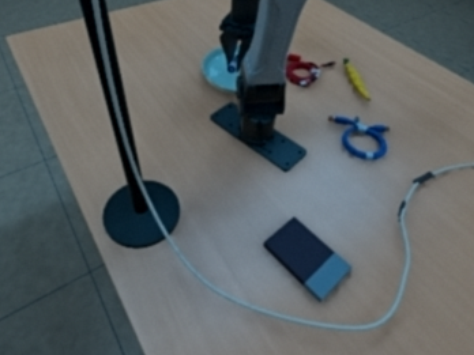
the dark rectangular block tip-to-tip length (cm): 10.8
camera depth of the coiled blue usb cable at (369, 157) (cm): 65.5
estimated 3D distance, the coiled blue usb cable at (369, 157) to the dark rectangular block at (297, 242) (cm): 23.9
